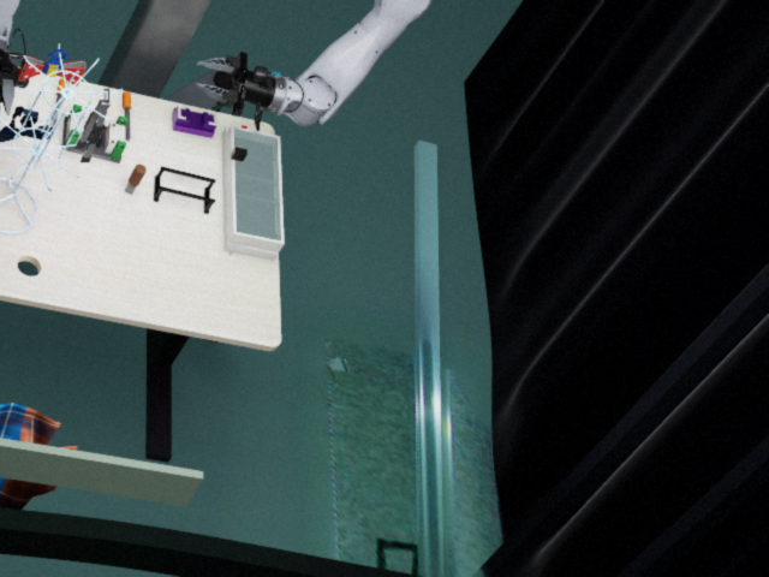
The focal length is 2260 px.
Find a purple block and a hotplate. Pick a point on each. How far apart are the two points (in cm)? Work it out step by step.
Purple block: pixel (183, 123), depth ~ 496.1 cm
Hotplate: pixel (261, 221), depth ~ 484.1 cm
Gap in the image plane ~ 28.0 cm
Depth gap = 496.1 - 484.1 = 12.0 cm
Total distance = sqrt(gap in the image plane**2 + depth gap**2) = sqrt(28.0**2 + 12.0**2) = 30.5 cm
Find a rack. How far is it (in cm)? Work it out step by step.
Position in the image: (158, 194)
Edges: (153, 182), (210, 196)
Size in pixels = sqrt((210 - 153)**2 + (196 - 182)**2) = 59 px
Real size ~ 12.7 cm
Distance = focal length * real size / size in pixels = 2260 * 12.7 / 59 = 486.5 cm
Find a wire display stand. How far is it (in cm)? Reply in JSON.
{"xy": [39, 152], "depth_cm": 452.6}
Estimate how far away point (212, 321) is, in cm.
472.0
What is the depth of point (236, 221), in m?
4.814
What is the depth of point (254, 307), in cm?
478.3
